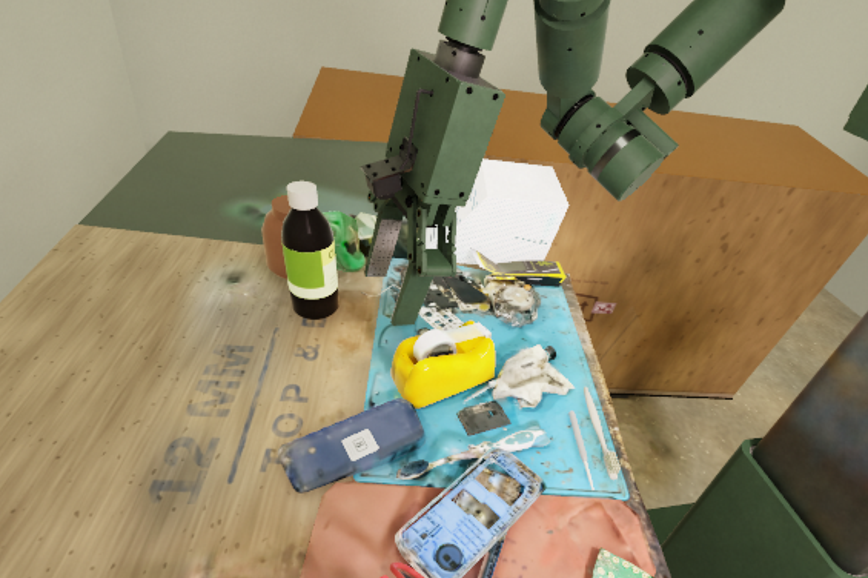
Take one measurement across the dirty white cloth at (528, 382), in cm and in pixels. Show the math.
True size ≈ 5.8 cm
Opposite edges: (515, 355), (538, 402)
Apparent size = √((538 − 515)² + (402 − 355)²) = 52 px
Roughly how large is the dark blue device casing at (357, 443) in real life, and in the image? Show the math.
True size ≈ 12.5 cm
Opposite edges: (286, 472), (419, 419)
Apparent size = √((419 − 286)² + (472 − 419)²) = 143 px
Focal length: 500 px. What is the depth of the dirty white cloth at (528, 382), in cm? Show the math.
Depth = focal length × true size ÷ apparent size = 500 × 5.8 ÷ 52 = 55.8 cm
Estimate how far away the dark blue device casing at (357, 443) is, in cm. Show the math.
Depth = focal length × true size ÷ apparent size = 500 × 12.5 ÷ 143 = 43.7 cm
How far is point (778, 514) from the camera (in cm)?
47.2
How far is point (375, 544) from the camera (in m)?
0.39
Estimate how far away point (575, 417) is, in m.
0.51
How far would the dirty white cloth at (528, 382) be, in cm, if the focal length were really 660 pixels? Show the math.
Depth = focal length × true size ÷ apparent size = 660 × 5.8 ÷ 52 = 73.6 cm
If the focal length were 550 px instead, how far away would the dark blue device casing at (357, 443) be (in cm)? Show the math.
Depth = focal length × true size ÷ apparent size = 550 × 12.5 ÷ 143 = 48.1 cm
